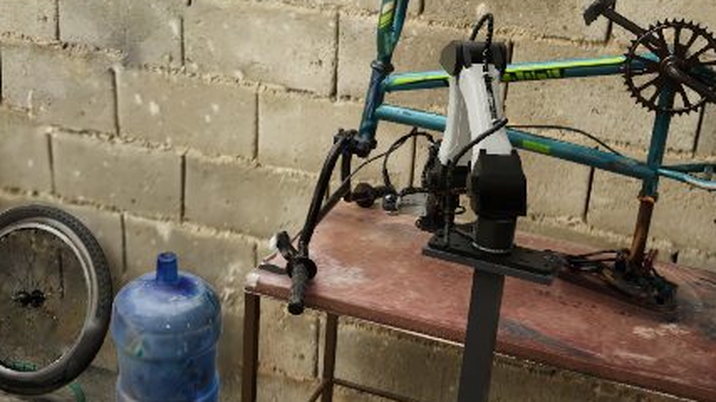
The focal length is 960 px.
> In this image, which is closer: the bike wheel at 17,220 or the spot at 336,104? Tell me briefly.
Looks like the spot at 336,104.
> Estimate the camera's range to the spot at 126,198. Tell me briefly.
The depth is 2.65m.
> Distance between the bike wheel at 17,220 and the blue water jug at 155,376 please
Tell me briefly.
My estimate is 0.68m.
